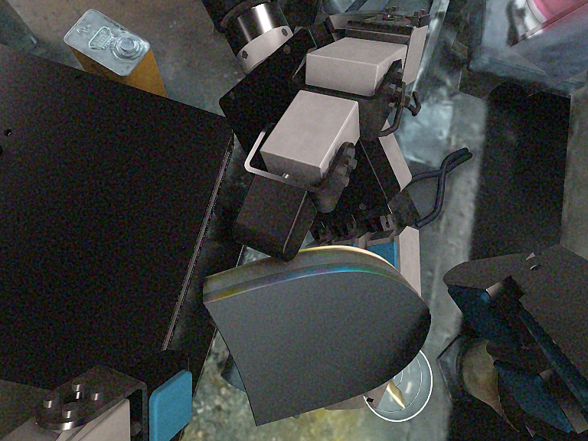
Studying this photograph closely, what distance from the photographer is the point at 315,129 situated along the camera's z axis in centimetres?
13.4

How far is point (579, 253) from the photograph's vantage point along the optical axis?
0.26 meters

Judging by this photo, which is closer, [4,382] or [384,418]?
[384,418]

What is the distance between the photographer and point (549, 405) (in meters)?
0.11

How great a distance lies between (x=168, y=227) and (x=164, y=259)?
0.186 ft

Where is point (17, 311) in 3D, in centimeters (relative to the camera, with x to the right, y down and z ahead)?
(-42.8, 14.2, 54.3)

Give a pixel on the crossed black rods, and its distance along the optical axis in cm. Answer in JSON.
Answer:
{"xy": [462, 152], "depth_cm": 45.1}

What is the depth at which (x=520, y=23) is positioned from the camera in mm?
289

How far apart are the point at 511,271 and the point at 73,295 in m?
0.62

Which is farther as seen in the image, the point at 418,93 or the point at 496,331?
the point at 418,93

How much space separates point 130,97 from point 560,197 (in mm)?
701

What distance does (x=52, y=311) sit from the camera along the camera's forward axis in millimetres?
552

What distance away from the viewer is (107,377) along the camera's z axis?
0.11 meters

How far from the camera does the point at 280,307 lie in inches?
5.01

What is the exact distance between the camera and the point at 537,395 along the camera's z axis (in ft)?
0.38

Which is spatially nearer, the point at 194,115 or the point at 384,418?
the point at 384,418

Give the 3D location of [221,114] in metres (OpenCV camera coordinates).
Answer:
(-0.215, -0.315, 1.042)

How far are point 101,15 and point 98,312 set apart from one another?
26.47 inches
